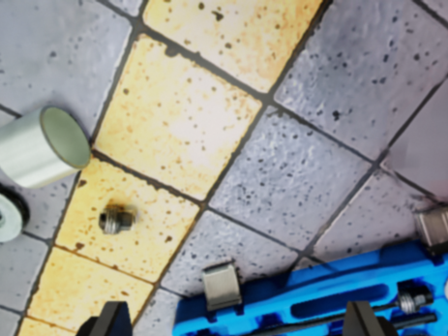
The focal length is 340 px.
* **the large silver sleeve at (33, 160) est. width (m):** 0.09
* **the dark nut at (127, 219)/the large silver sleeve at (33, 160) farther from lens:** dark nut
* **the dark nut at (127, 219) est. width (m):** 0.04
